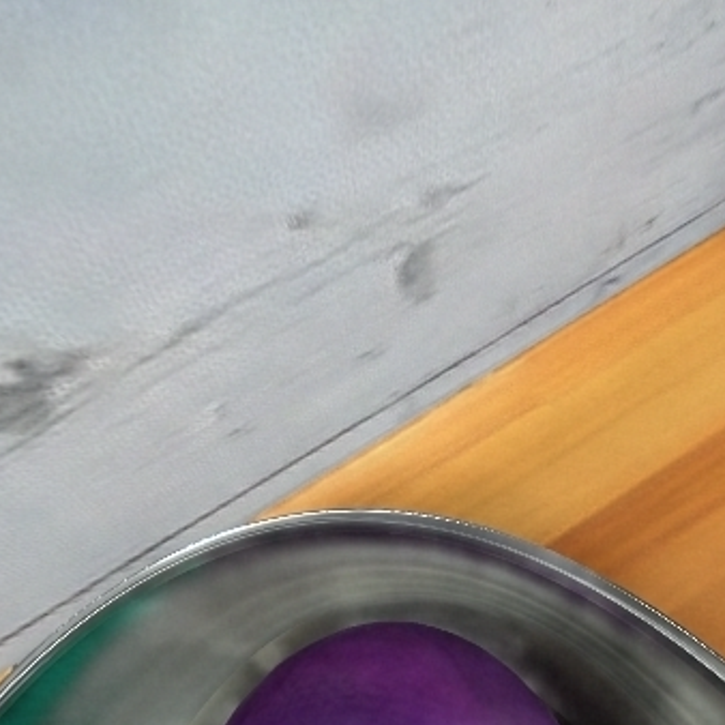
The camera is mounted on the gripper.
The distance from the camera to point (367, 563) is 83 mm.
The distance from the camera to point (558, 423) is 129 mm.
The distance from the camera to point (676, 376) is 127 mm.
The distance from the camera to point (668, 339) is 134 mm.
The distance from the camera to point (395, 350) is 120 mm.
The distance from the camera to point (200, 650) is 94 mm.
